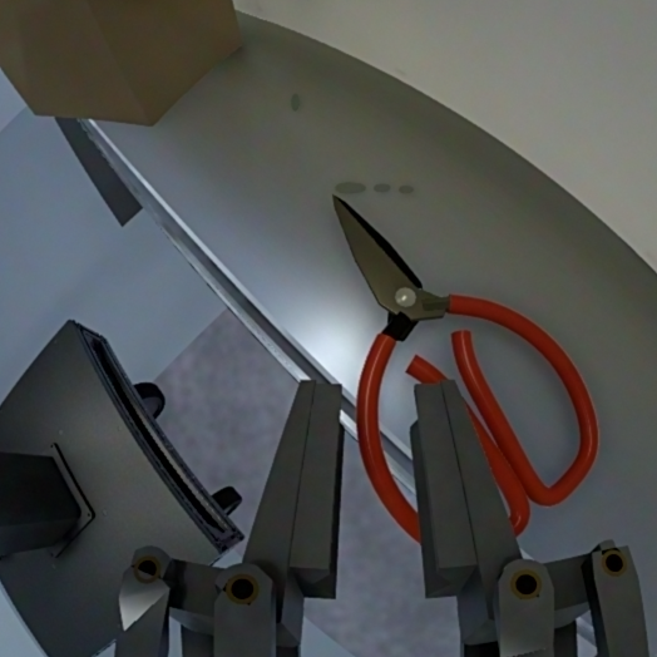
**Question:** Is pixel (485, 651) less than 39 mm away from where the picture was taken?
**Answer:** no

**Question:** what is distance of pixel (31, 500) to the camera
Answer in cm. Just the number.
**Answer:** 43.5

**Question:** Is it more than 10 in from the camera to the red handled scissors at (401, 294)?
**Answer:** no

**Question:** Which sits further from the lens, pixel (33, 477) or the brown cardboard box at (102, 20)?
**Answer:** pixel (33, 477)

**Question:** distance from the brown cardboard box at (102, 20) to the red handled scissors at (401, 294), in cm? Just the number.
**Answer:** 20.9

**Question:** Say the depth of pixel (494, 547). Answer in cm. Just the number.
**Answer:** 5.9

